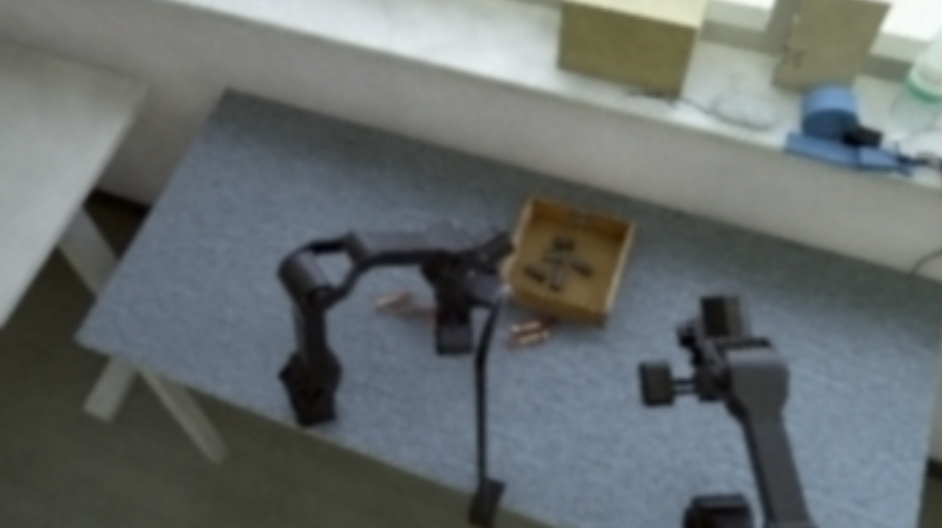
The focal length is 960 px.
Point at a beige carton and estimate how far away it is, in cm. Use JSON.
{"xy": [613, 4], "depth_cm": 139.9}
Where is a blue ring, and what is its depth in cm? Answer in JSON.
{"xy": [831, 107], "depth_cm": 135.5}
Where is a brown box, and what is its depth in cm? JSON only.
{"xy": [578, 300], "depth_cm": 162.1}
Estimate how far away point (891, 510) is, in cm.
138.9
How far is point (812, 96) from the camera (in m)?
1.38
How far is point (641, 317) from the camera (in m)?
1.59
